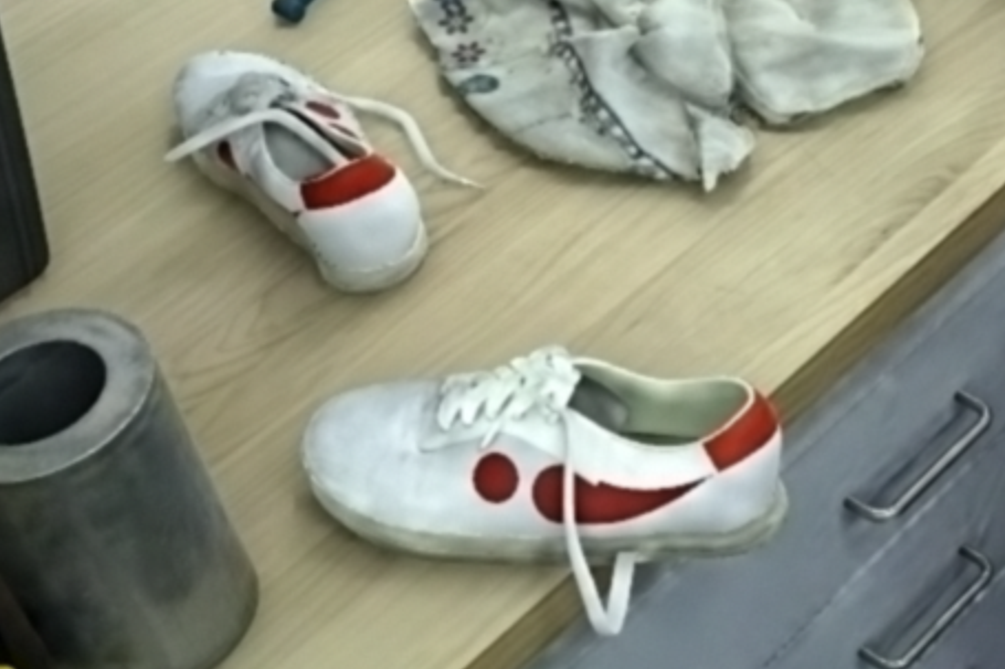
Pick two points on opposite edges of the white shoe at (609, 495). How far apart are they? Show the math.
Real span ≈ 23.6 cm
Edges: (300, 440), (781, 526)
Span in pixels = √((781 - 300)² + (526 - 440)²) = 489 px
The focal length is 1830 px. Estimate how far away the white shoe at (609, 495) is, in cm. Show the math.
Distance from the camera = focal length × real span / span in pixels = 1830 × 23.6 / 489 = 88.3 cm
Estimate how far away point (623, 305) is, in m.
0.977
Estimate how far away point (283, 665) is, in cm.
83.9
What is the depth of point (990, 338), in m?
1.067
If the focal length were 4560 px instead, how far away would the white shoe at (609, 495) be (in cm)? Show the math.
Distance from the camera = focal length × real span / span in pixels = 4560 × 23.6 / 489 = 220.1 cm
